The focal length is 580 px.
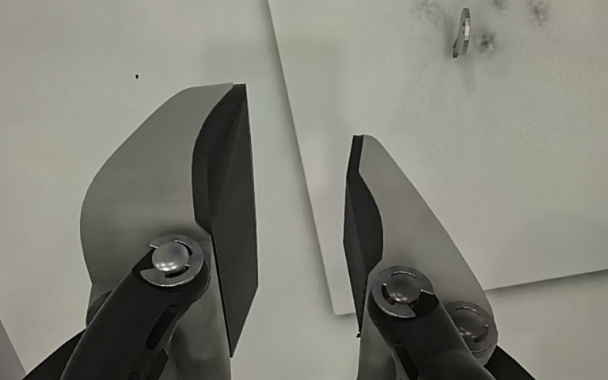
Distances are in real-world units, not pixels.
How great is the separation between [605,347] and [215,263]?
0.231 m

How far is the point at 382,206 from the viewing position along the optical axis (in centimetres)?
10.6

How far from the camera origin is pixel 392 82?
26.8 centimetres

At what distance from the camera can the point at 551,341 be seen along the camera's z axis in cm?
26.6

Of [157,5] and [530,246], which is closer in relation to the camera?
[530,246]

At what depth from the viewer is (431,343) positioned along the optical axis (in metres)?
0.078

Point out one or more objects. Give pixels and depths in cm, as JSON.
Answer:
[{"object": "silver key", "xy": [464, 26], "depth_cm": 23.2}]

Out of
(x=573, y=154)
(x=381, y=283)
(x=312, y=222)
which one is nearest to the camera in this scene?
(x=381, y=283)

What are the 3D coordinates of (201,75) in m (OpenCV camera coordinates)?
(-0.052, -0.058, 0.293)

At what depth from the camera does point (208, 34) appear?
292 mm

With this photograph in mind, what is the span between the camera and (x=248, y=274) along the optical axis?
0.416 ft

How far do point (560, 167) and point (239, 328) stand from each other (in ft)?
0.609

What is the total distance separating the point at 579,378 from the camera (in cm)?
26.4

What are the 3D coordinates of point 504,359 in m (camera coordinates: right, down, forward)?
(0.032, 0.027, 0.092)

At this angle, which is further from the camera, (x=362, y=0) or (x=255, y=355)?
(x=255, y=355)

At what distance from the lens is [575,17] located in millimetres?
253

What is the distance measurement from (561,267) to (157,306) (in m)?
0.224

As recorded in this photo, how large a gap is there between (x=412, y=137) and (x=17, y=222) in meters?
0.214
